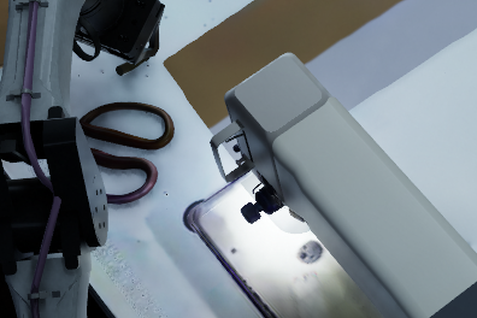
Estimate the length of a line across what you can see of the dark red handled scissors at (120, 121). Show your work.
True size ≈ 10.0 cm
Edges: (84, 114), (174, 132)
Apparent size = √((174 - 84)² + (132 - 114)²) = 92 px
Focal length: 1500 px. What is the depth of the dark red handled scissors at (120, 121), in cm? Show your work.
Distance from the camera = focal length × true size / apparent size = 1500 × 10.0 / 92 = 163.0 cm
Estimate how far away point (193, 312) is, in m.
1.483
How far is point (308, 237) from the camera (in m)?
1.521
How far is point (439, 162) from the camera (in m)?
1.562
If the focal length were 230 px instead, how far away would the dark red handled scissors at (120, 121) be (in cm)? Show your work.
Distance from the camera = focal length × true size / apparent size = 230 × 10.0 / 92 = 25.0 cm
